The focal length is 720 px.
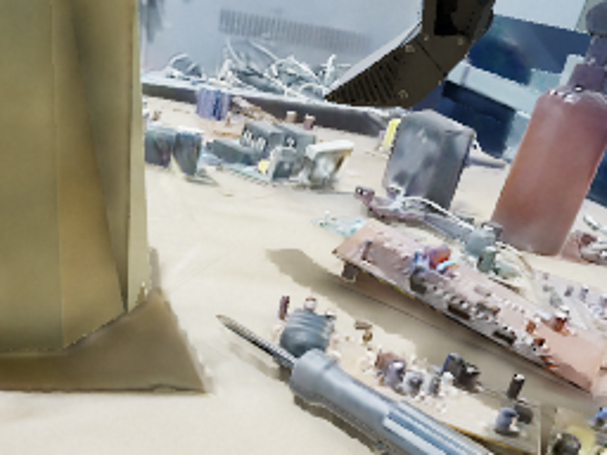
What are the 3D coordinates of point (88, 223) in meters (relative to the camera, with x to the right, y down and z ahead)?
(-0.084, -0.001, 0.272)

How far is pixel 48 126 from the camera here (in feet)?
0.781

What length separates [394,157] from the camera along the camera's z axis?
68.4 cm

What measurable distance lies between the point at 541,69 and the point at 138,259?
152.9 centimetres

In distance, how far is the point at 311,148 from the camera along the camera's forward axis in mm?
615

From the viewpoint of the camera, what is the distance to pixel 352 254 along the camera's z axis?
1.422 feet

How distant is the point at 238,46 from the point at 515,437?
75.2 centimetres

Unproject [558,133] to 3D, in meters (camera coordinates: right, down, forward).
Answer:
(0.190, -0.071, 0.588)

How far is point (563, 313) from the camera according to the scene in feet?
1.404

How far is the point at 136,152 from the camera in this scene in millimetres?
274

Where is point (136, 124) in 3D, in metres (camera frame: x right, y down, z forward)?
(-0.063, -0.039, 0.266)

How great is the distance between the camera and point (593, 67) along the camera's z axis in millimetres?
586

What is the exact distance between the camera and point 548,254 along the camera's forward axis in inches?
24.27

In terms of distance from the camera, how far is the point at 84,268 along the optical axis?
276 millimetres
